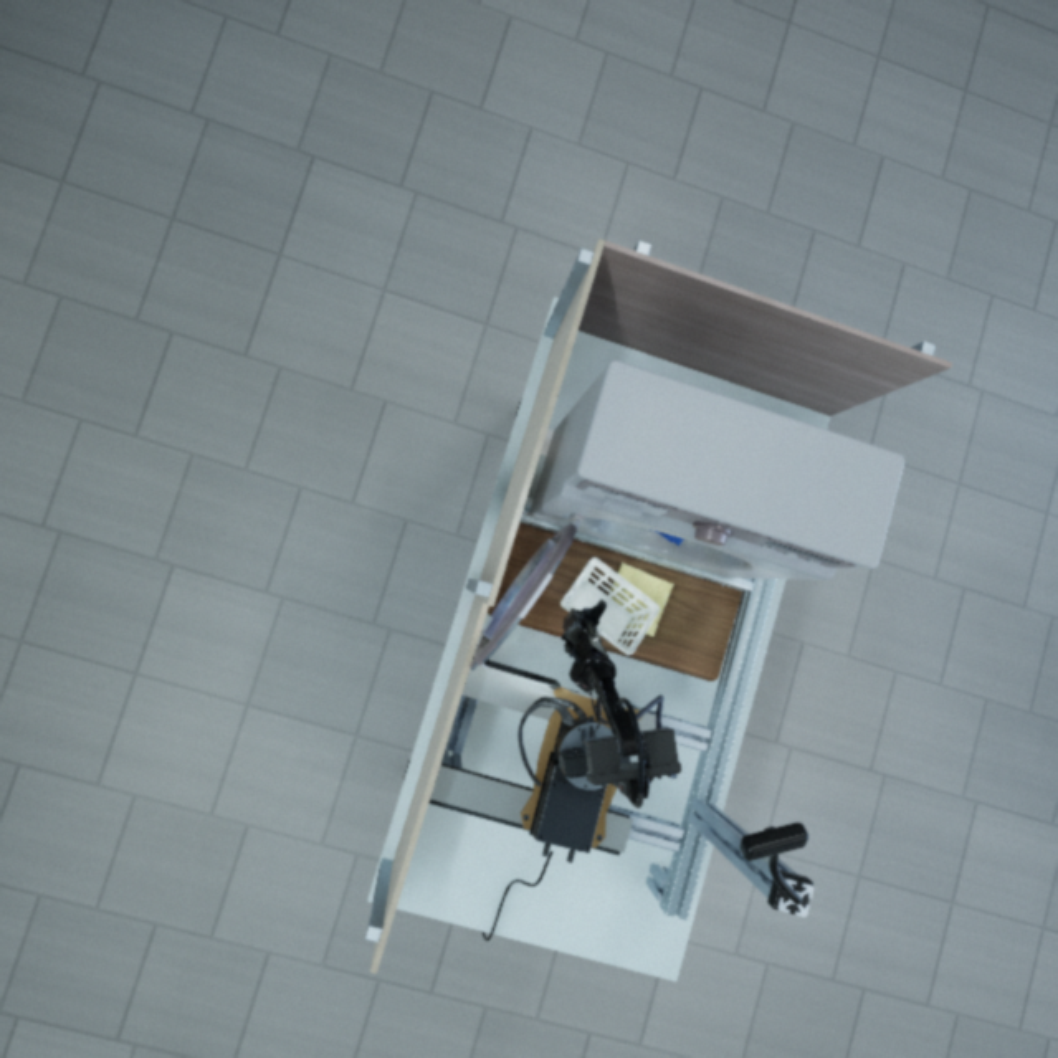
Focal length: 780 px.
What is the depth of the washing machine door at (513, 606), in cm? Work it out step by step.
Physical size ≈ 25.5 cm
Edges: (471, 671), (570, 522)
Apparent size = √((570 - 471)² + (671 - 522)²) = 179 px
Distance = focal length · physical size / apparent size = 780 · 25.5 / 179 = 111.1 cm
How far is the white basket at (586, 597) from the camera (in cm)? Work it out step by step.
Physical size ≈ 14.6 cm
Edges: (576, 580), (646, 632)
Apparent size = √((646 - 576)² + (632 - 580)²) = 87 px
Distance = focal length · physical size / apparent size = 780 · 14.6 / 87 = 130.9 cm
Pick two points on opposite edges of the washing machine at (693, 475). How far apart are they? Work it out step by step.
Physical size ≈ 47.3 cm
Edges: (553, 432), (885, 535)
Apparent size = √((885 - 553)² + (535 - 432)²) = 348 px
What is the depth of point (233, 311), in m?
2.188
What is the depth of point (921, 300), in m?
2.434
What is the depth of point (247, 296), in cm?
219.5
